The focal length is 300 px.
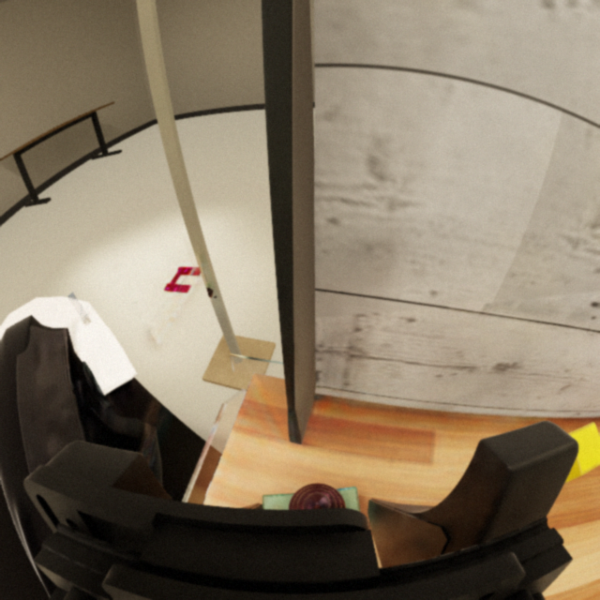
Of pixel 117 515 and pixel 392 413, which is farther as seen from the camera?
pixel 392 413

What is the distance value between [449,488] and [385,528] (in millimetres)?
123

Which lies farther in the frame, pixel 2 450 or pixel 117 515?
pixel 2 450

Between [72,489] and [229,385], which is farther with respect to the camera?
[229,385]

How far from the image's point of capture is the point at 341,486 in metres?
0.187

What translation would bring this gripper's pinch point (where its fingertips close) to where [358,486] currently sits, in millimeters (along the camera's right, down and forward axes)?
(34, 28, 58)

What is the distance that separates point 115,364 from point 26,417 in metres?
0.141

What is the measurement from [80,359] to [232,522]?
42.1 cm

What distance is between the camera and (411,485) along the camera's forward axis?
181 mm

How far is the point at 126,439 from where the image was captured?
26.3 centimetres

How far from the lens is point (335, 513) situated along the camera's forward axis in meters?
0.032

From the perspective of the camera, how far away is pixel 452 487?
174 millimetres

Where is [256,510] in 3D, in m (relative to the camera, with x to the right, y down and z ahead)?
(-0.006, 0.028, 0.033)

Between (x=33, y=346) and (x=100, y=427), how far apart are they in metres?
0.206

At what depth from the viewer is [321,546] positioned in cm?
2.8

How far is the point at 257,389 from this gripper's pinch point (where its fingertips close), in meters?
0.132

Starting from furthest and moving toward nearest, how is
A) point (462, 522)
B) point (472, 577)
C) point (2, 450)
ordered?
point (2, 450) > point (462, 522) > point (472, 577)

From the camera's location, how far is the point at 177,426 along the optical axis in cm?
42.0

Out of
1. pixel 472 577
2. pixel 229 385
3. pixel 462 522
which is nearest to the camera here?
pixel 472 577

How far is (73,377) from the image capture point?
288mm

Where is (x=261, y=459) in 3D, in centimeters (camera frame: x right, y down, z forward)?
(-3.0, 12.2, 20.4)

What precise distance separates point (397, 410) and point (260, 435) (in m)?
0.113

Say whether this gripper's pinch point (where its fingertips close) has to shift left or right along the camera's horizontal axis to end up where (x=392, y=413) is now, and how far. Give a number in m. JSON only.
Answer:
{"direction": "right", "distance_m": 0.067}

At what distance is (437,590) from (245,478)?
0.211m

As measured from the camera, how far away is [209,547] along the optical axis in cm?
2.7

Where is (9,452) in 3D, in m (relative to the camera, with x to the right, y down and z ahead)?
(-0.345, 0.181, 0.200)

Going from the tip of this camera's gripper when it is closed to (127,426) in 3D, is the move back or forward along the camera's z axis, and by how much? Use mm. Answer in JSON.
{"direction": "forward", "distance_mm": 150}
